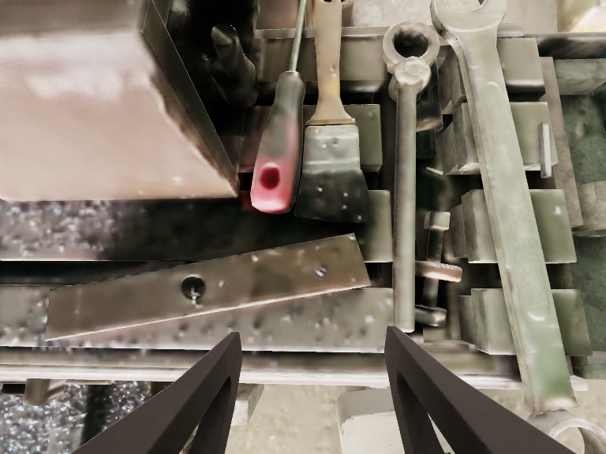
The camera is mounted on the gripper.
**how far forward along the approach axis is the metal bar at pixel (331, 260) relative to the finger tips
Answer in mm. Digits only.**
49

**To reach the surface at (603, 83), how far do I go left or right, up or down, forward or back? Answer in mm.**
right 228, up 100, forward 173

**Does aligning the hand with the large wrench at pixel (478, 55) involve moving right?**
yes

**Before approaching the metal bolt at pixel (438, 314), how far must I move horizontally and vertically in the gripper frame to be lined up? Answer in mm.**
right 77, down 33

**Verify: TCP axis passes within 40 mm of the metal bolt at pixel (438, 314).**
no

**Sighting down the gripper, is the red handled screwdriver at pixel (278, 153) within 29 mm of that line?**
no

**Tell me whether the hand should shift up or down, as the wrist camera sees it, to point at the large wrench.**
up

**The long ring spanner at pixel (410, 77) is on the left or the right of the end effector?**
right

